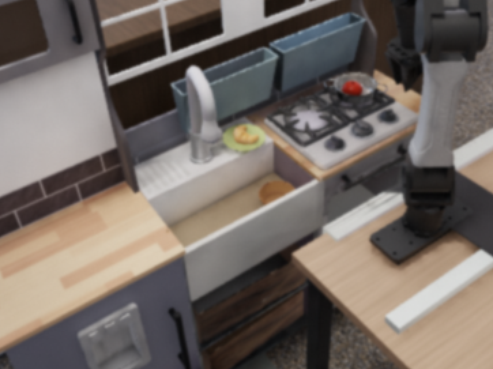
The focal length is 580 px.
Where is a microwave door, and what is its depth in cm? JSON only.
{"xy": [3, 40], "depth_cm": 91.1}
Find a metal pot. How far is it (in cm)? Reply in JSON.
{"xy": [367, 97], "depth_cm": 133.7}
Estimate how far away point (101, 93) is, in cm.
110.4
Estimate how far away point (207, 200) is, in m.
1.297
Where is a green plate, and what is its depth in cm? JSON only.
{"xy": [228, 134], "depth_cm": 133.3}
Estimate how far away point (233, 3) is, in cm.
121.3
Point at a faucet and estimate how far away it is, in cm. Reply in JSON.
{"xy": [209, 123], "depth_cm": 108.8}
